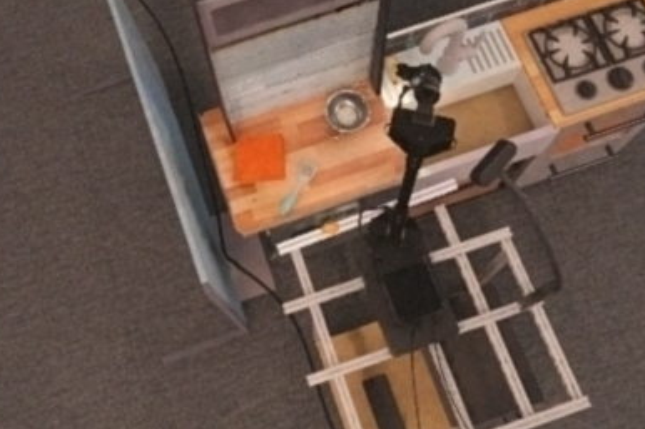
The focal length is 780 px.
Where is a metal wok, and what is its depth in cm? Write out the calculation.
Position in the image: (343, 111)
Endpoints: (325, 116), (370, 110)
Apparent size = √((370 − 325)² + (116 − 110)²) = 45 px
True size ≈ 9.6 cm
Depth = focal length × true size ÷ apparent size = 780 × 9.6 ÷ 45 = 166.4 cm
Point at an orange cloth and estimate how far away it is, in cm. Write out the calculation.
Position in the image: (259, 156)
Endpoints: (236, 160), (283, 157)
Apparent size = √((283 − 236)² + (160 − 157)²) = 47 px
True size ≈ 10.2 cm
Depth = focal length × true size ÷ apparent size = 780 × 10.2 ÷ 47 = 169.3 cm
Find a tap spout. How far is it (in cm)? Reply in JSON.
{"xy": [453, 49], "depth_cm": 161.1}
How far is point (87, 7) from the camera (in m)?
2.43
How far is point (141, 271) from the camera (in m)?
2.11
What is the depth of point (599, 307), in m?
2.00
